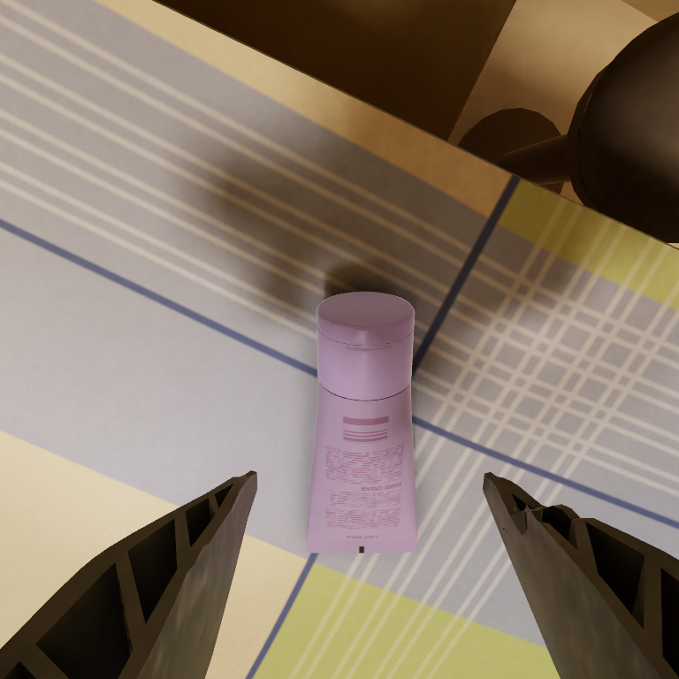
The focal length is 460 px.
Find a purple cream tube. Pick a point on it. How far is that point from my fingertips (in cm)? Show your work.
Where the fingertips would meet: at (370, 480), depth ≈ 10.9 cm
Purple cream tube: at (382, 476), depth ≈ 15.5 cm
Forward = object depth - fingertip depth = 15.5 - 10.9 = 4.6 cm
Right of the fingertips ≈ 0.7 cm
Down from the fingertips ≈ 1.3 cm
Total distance = √(forward² + right² + down²) = √(4.6² + 0.7² + 1.3²) = 4.8 cm
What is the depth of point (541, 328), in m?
0.160
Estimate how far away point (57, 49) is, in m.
0.137
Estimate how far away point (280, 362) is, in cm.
16.4
